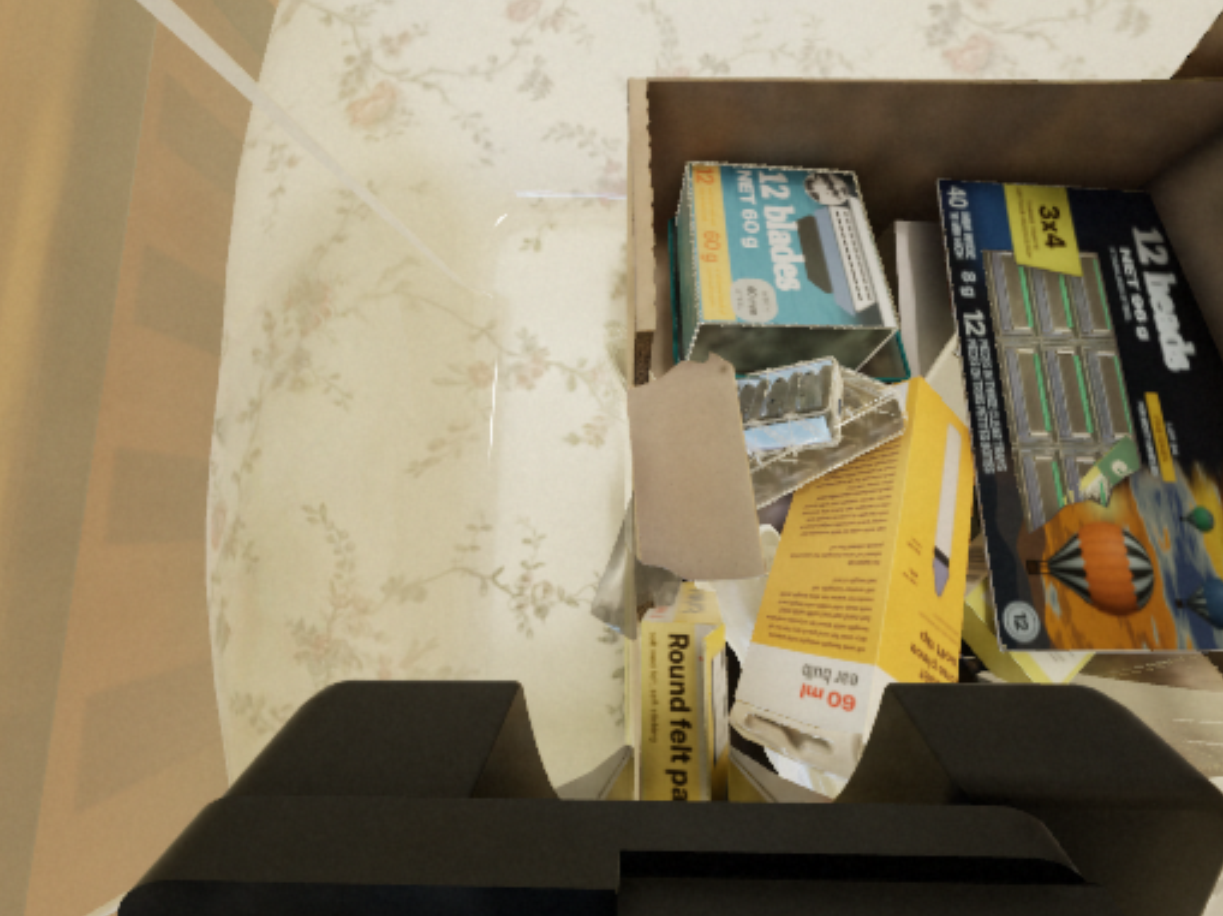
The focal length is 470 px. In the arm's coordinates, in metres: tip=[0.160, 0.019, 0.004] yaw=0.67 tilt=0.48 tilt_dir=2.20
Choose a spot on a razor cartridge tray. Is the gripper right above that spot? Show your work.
Razor cartridge tray: pixel (870, 412)
Spot straight below the gripper: (664, 674)
Gap right in the image ~ 0.073 m
Gap up in the image ~ 0.105 m
Image right, in the arm's axes = (cos(yaw), sin(yaw)) = (cos(0.67), sin(0.67)) = (0.784, 0.621)
Image up, in the arm's axes = (-sin(yaw), cos(yaw)) = (-0.621, 0.784)
Move = gap right * image right + gap up * image up = 0.073 * (0.784, 0.621) + 0.105 * (-0.621, 0.784) = (-0.008, 0.128) m
Goal = tip + move = (0.160, 0.019) + (-0.008, 0.128) = (0.152, 0.147) m
Distance to move = sqrt((-0.008)**2 + 0.128**2) = 0.128 m
Lined up (within 0.02 m)? 0.128 >= 0.02, so no
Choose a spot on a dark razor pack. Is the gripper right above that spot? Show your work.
Dark razor pack: pixel (1118, 515)
Spot straight below the gripper: (664, 674)
Gap right in the image ~ 0.179 m
Gap up in the image ~ 0.068 m
Image right, in the arm's axes = (cos(yaw), sin(yaw)) = (cos(0.67), sin(0.67)) = (0.784, 0.621)
Image up, in the arm's axes = (-sin(yaw), cos(yaw)) = (-0.621, 0.784)
Move = gap right * image right + gap up * image up = 0.179 * (0.784, 0.621) + 0.068 * (-0.621, 0.784) = (0.098, 0.164) m
Goal = tip + move = (0.160, 0.019) + (0.098, 0.164) = (0.258, 0.183) m
Distance to move = sqrt(0.098**2 + 0.164**2) = 0.191 m
Lined up (within 0.02 m)? 0.191 >= 0.02, so no
